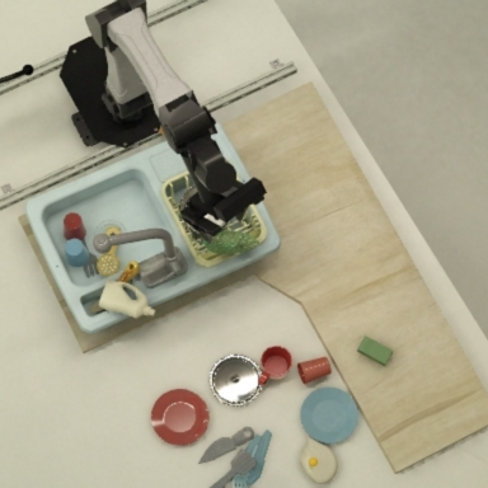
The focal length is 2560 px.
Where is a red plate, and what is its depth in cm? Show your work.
Pixel: (177, 423)
Endpoints: (151, 416), (209, 416)
Size in pixels = 209 - 151 = 58 px
Physical size ≈ 10.5 cm
Depth = focal length * physical size / size in pixels = 2560 * 10.5 / 58 = 463.4 cm
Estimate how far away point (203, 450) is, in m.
4.605
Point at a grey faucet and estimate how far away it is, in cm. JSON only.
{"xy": [165, 271], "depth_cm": 459.1}
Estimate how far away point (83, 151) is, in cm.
478.5
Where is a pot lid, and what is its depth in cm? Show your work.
Pixel: (226, 375)
Endpoints: (235, 354), (235, 406)
Size in pixels = 406 - 354 = 52 px
Physical size ≈ 9.6 cm
Depth = focal length * physical size / size in pixels = 2560 * 9.6 / 52 = 472.6 cm
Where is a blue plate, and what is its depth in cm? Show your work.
Pixel: (329, 423)
Endpoints: (300, 415), (358, 415)
Size in pixels = 358 - 300 = 58 px
Physical size ≈ 10.5 cm
Depth = focal length * physical size / size in pixels = 2560 * 10.5 / 58 = 463.4 cm
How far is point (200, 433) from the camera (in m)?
4.607
